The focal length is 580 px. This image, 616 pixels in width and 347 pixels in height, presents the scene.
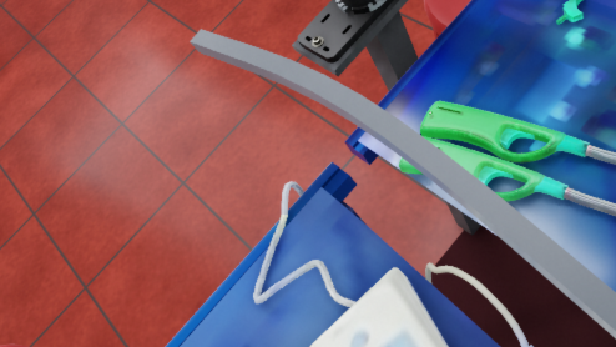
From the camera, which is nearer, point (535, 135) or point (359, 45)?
point (535, 135)

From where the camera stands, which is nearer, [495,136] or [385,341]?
[385,341]

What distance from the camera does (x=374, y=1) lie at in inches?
27.20

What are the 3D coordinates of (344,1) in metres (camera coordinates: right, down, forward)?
(0.046, -0.210, 0.703)

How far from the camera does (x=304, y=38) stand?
0.724m

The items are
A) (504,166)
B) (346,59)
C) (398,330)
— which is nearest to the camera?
(398,330)

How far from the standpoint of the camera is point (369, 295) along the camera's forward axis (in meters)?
0.508

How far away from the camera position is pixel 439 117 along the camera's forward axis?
575mm

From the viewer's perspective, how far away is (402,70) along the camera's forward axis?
80.9 centimetres

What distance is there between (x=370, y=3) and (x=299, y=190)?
244 millimetres

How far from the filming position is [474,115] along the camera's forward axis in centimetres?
56.0

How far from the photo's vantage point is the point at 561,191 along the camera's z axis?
493 millimetres

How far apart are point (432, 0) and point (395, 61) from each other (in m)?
0.360

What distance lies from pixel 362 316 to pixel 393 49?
40.5 cm

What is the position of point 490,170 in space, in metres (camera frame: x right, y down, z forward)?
(0.173, -0.003, 0.531)

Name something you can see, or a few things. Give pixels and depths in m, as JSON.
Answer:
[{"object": "green lighter", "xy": [486, 167], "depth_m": 0.534}]

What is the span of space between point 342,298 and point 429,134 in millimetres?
189

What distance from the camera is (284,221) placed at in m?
0.617
